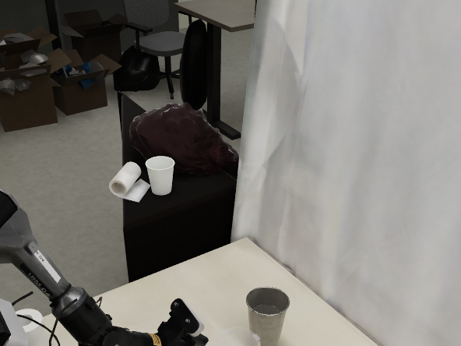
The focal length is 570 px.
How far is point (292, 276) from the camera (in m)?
1.408
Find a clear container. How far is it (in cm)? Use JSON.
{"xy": [237, 340], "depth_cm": 104.7}
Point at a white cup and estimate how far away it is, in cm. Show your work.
Pixel: (163, 185)
Opposite edges: (160, 156), (160, 194)
Size in the image = 194 - 156 = 38 px
Real size ≈ 10.3 cm
Depth = focal length × real size / size in the image = 570 × 10.3 / 38 = 154.5 cm
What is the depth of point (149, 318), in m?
1.288
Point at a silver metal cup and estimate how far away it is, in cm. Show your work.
Pixel: (268, 308)
Opposite edges: (248, 321), (284, 317)
Size in the image = √((284 - 248)² + (321 - 317)²) = 36 px
Real size ≈ 7.6 cm
Depth = focal length × real size / size in the image = 570 × 7.6 / 36 = 120.3 cm
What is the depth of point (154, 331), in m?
1.254
